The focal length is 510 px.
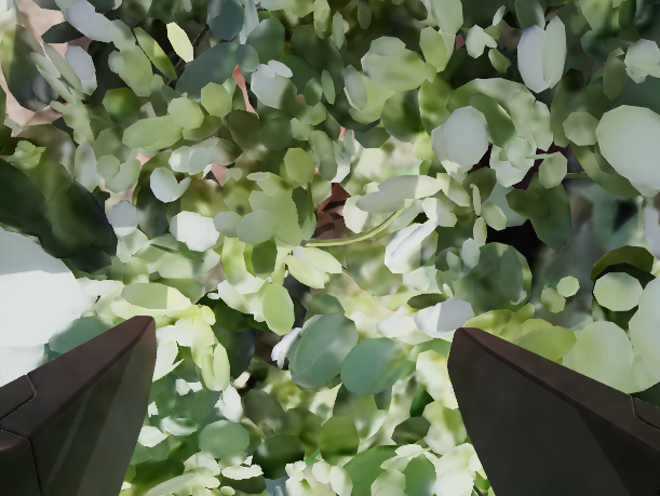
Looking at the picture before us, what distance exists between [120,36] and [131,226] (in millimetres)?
47

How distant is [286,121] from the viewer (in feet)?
0.411

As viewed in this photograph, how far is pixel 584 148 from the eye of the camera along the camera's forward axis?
12.9 cm

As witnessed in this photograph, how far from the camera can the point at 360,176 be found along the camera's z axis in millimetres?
189

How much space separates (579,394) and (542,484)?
15 millimetres

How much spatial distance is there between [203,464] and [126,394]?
0.194 ft

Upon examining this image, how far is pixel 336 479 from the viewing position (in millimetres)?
115

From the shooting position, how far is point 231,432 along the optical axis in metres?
0.129

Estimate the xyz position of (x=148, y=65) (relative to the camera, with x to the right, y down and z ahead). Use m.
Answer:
(-0.045, -0.043, 0.122)

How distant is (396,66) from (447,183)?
1.15 inches

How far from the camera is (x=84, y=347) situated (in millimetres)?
79

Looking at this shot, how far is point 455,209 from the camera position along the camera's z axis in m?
0.133

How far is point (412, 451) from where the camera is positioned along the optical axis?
0.409 ft

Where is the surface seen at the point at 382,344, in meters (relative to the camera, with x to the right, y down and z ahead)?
(0.012, 0.026, 0.136)

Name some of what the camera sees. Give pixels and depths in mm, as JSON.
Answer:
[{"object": "small leafy weed", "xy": [256, 290], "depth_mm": 124}]
